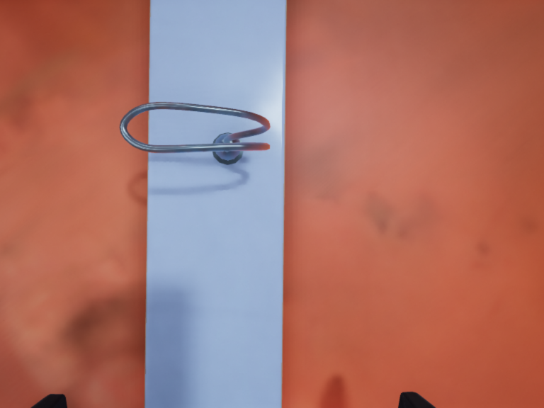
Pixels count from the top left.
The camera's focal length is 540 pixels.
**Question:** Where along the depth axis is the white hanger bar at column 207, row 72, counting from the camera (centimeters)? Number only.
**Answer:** 13.3

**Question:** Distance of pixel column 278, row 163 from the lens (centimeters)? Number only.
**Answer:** 13.4

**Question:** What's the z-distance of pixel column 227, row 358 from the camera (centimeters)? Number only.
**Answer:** 13.3

